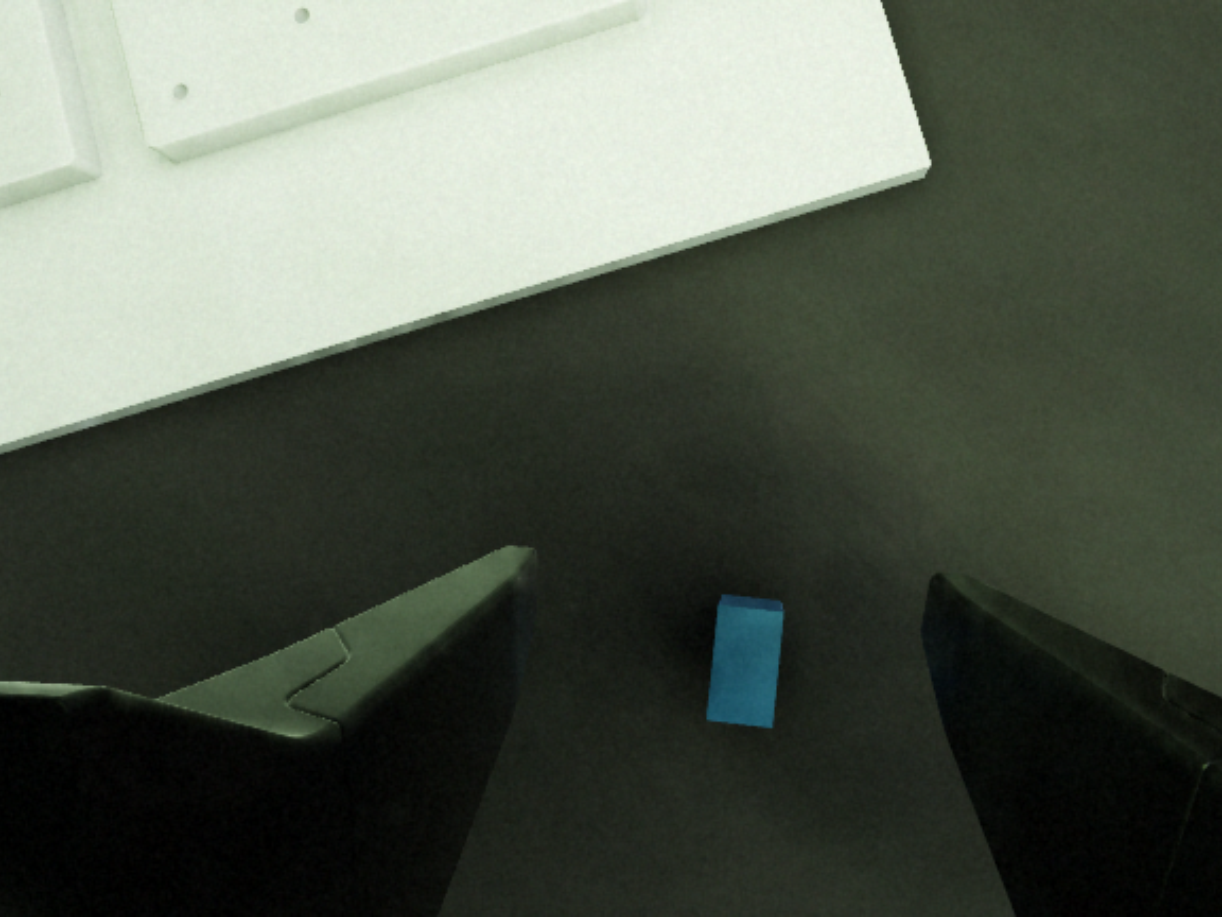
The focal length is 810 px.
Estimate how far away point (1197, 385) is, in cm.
17.0
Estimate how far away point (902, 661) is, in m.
0.17
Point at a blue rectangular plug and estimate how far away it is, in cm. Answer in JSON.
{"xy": [745, 639], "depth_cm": 14.6}
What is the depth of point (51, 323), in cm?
17.8
